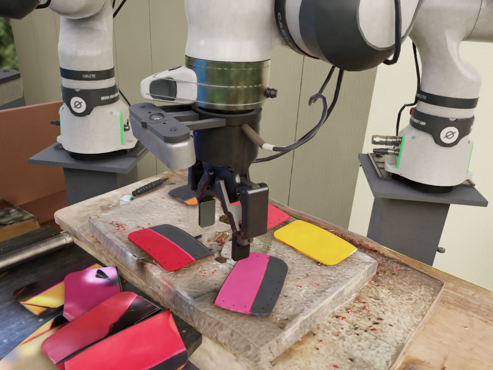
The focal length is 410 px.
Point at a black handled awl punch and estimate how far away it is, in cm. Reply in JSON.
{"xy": [138, 191], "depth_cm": 78.0}
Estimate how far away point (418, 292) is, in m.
0.564
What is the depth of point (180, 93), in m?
0.410
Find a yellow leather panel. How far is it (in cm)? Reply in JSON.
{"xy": [326, 251], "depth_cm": 58.6}
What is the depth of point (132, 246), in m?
0.584
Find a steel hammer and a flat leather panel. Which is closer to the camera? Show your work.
Steel hammer: at (9, 261), depth ≈ 57.6 cm
Flat leather panel: at (244, 287), depth ≈ 50.2 cm
Comparison: 50.2 < 57.6
Answer: flat leather panel
